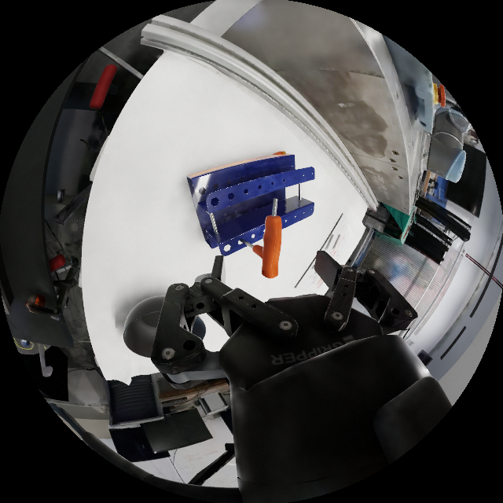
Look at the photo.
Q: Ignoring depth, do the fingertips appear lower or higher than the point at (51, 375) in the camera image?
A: In the camera image, the fingertips appear higher than the point at (51, 375).
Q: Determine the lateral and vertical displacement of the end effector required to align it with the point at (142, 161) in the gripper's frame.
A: It's 16.0 cm to the left and 10.9 cm up in the gripper's frame.
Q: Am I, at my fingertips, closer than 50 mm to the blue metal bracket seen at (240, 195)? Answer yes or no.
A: No.
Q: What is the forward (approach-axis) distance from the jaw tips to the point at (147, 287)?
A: Looks like 10.0 cm.
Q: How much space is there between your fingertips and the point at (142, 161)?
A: My estimate: 21.2 cm.
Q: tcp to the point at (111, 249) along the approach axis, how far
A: 6.5 cm more.
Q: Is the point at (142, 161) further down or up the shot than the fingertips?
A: The point at (142, 161) is further up in the shot.
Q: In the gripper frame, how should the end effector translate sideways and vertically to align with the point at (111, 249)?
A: The sideways and vertical offset from the gripper's axis to the point at (111, 249) is 22.8 cm to the left and 1.1 cm down.
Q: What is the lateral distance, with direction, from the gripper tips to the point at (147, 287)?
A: Around 20.4 cm to the left.
